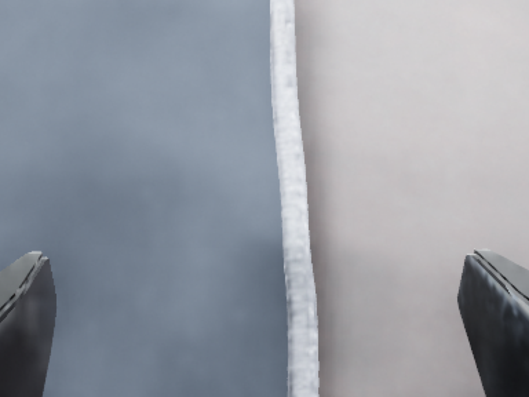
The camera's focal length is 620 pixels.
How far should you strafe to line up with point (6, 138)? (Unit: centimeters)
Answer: 5.1 cm left
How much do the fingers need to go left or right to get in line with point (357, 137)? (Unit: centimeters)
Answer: 3.1 cm right
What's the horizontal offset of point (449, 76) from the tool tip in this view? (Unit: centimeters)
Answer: 5.6 cm right
